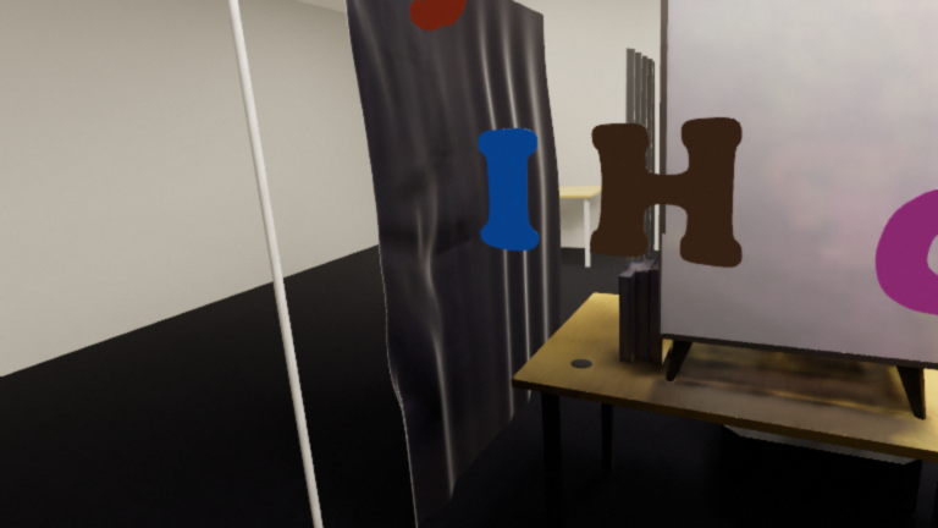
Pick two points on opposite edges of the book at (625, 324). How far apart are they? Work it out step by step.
Physical size ≈ 28.5 cm
Opposite edges: (623, 361), (630, 262)
Size in the image = √((630 - 623)² + (361 - 262)²) = 99 px
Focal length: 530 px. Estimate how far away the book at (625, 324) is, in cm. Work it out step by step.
Distance = focal length × physical size / size in the image = 530 × 28.5 / 99 = 152.6 cm
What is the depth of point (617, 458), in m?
2.27
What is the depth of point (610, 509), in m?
1.98
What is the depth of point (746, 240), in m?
1.19
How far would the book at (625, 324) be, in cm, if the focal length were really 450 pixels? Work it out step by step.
Distance = focal length × physical size / size in the image = 450 × 28.5 / 99 = 129.5 cm
